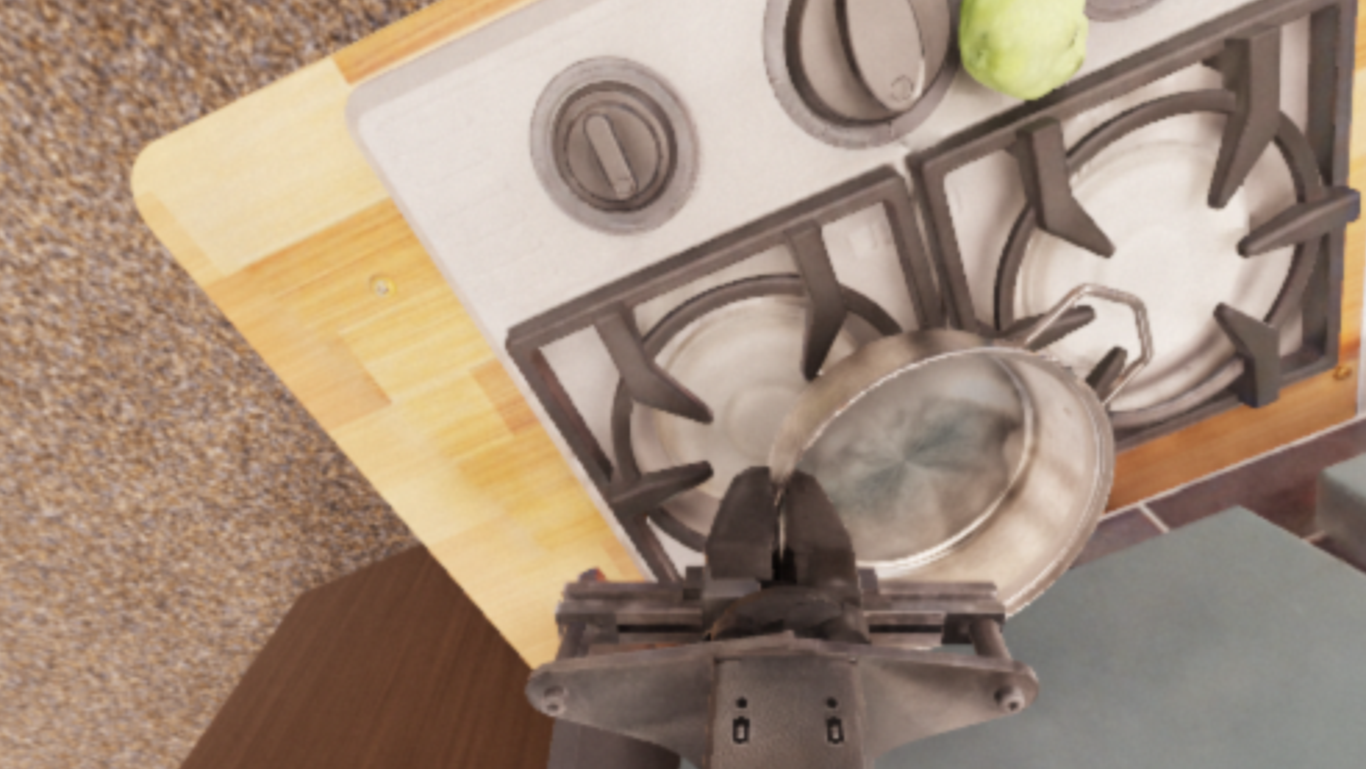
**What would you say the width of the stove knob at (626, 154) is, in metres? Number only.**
0.035

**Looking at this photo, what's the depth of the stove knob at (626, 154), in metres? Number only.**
0.185

